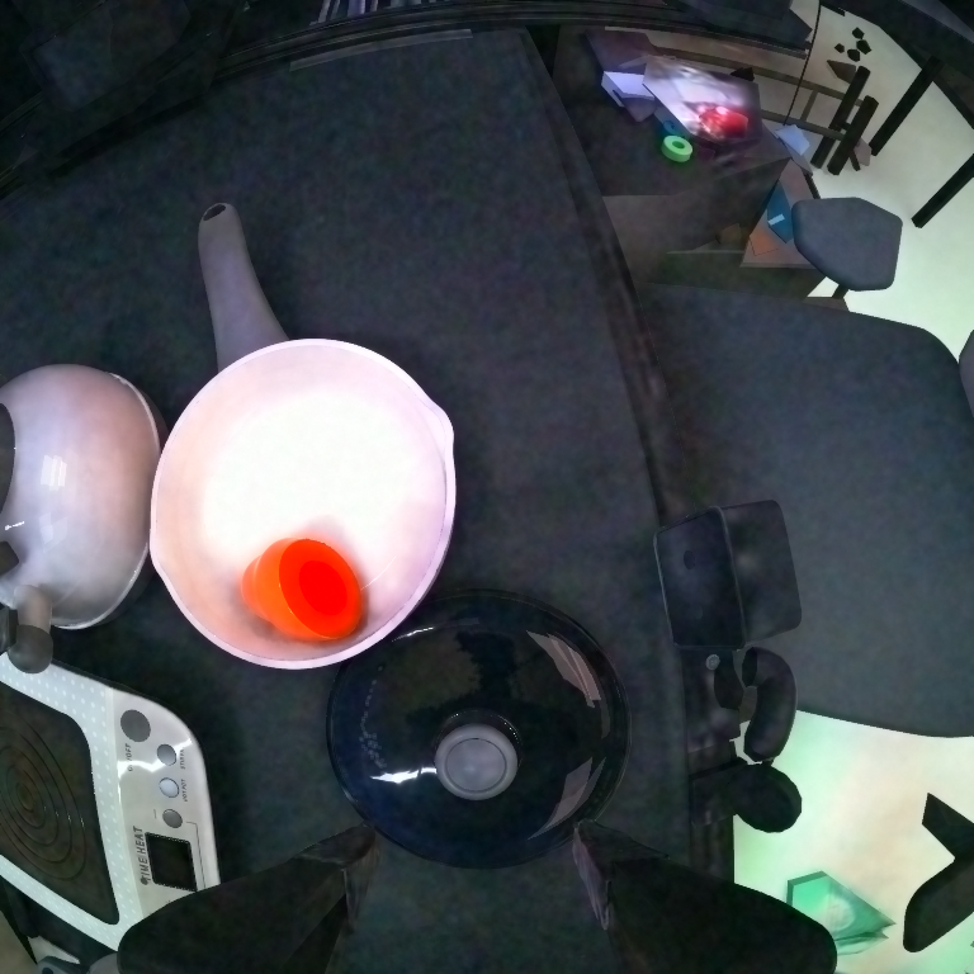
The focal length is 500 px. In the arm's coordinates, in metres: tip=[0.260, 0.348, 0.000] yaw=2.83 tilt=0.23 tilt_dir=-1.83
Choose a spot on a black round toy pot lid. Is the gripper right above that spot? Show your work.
Black round toy pot lid: at (514, 742)
Going straight down, the gripper lands at: (480, 798)
Offset right in the picture ≈ 0.011 m
Offset up in the picture ≈ 0.015 m
Picture right, in the arm's axes = (cos(yaw), sin(yaw)) = (cos(2.83), sin(2.83)) = (-0.952, 0.307)
Picture up, in the arm's axes = (-sin(yaw), cos(yaw)) = (-0.307, -0.952)
Move = offset right · picture right + offset up · picture up = 0.011 · (-0.952, 0.307) + 0.015 · (-0.307, -0.952) = (-0.015, -0.011) m
Target = tip + move = (0.260, 0.348) + (-0.015, -0.011) = (0.245, 0.337) m
Distance to move = √((-0.015)² + (-0.011)²) = 0.019 m
Lined up (within 0.02 m)? 0.019 < 0.02, so yes
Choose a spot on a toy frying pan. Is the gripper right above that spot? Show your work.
Toy frying pan: at (279, 472)
Going straight down, the gripper lands at: (480, 798)
Offset right in the picture ≈ -0.082 m
Offset up in the picture ≈ 0.114 m
Picture right, in the arm's axes = (cos(yaw), sin(yaw)) = (cos(2.83), sin(2.83)) = (-0.952, 0.307)
Picture up, in the arm's axes = (-sin(yaw), cos(yaw)) = (-0.307, -0.952)
Move = offset right · picture right + offset up · picture up = -0.082 · (-0.952, 0.307) + 0.114 · (-0.307, -0.952) = (0.043, -0.134) m
Target = tip + move = (0.260, 0.348) + (0.043, -0.134) = (0.303, 0.214) m
Distance to move = √(0.043² + (-0.134)²) = 0.141 m
Lined up (within 0.02 m)? 0.141 ≥ 0.02, so no
